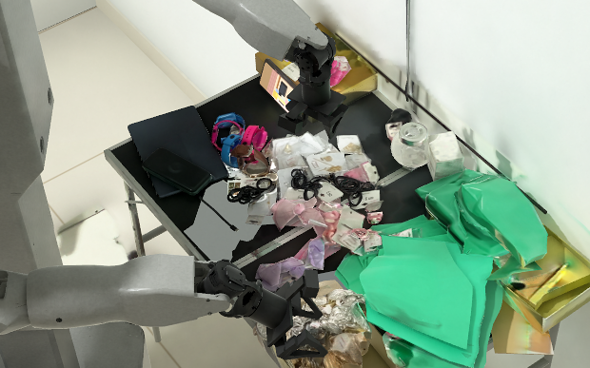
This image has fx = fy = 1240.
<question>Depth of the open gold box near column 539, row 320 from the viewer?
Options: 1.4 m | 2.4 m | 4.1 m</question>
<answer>2.4 m</answer>
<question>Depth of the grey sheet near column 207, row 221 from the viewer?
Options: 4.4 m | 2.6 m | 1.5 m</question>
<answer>2.6 m</answer>
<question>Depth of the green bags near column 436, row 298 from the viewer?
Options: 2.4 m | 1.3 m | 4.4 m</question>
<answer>2.4 m</answer>
